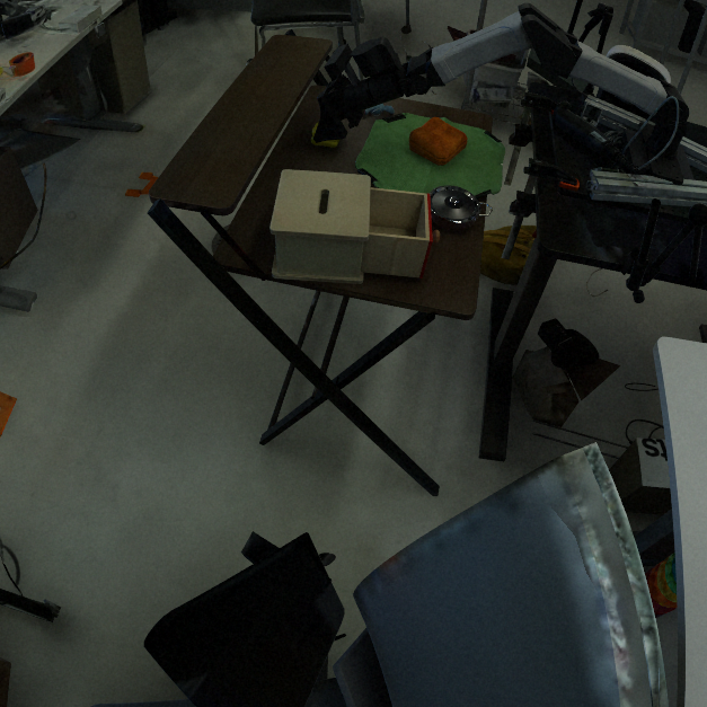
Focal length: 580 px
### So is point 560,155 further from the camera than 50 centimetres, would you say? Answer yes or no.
yes

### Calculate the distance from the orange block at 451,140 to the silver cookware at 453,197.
18.7 centimetres

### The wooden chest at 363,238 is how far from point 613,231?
45.6 centimetres

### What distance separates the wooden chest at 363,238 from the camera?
84.6 centimetres

